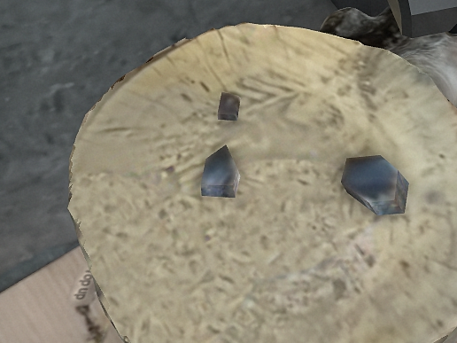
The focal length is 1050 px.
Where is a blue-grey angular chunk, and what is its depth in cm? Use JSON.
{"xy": [224, 185], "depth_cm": 77.9}
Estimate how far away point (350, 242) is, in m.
0.764
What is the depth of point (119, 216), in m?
0.783
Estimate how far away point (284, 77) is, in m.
0.830
